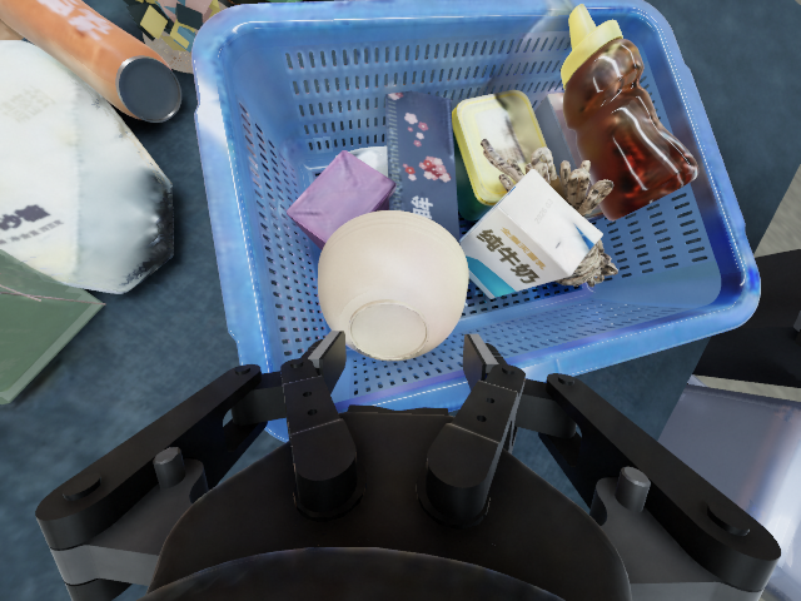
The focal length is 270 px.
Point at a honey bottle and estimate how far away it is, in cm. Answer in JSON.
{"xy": [611, 97], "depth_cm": 18.5}
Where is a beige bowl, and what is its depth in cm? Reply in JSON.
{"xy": [396, 256], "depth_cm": 15.4}
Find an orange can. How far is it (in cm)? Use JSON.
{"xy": [53, 29], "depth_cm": 19.8}
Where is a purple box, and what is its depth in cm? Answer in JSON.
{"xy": [342, 187], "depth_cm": 19.6}
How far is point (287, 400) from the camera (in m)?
0.07
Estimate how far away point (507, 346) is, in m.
0.19
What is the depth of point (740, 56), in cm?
36.4
